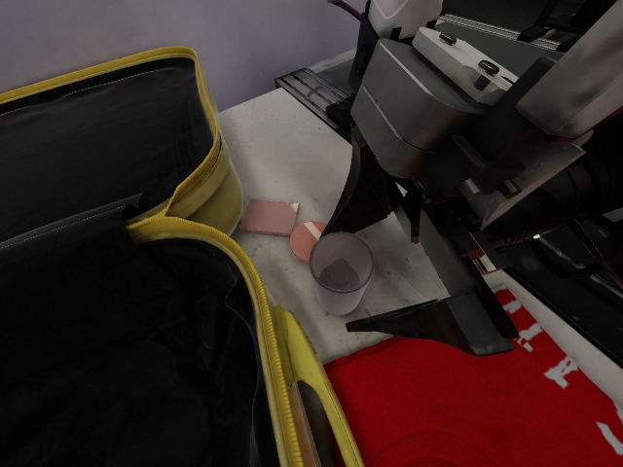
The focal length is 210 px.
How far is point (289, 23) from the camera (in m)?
0.461
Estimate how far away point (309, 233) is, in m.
0.260
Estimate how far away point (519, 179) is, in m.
0.069
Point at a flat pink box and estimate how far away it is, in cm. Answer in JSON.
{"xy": [255, 217], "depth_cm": 28.8}
